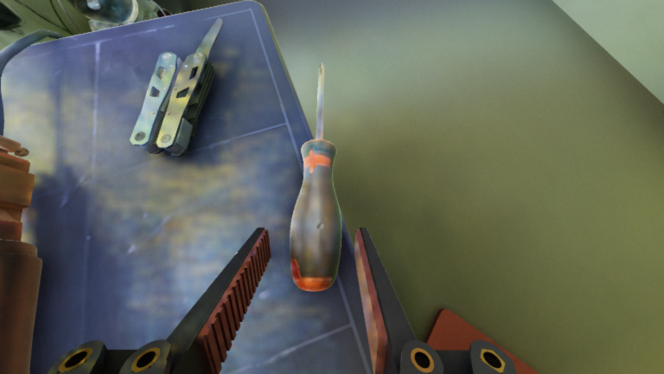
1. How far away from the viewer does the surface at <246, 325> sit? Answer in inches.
approximately 5.6 inches
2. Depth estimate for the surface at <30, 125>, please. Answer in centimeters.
approximately 19.6 centimeters
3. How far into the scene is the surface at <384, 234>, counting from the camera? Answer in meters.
approximately 0.877 meters
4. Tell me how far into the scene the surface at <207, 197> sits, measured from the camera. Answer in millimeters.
approximately 173 millimeters
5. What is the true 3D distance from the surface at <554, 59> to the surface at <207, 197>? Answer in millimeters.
approximately 1953 millimeters
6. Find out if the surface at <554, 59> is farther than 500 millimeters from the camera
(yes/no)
yes
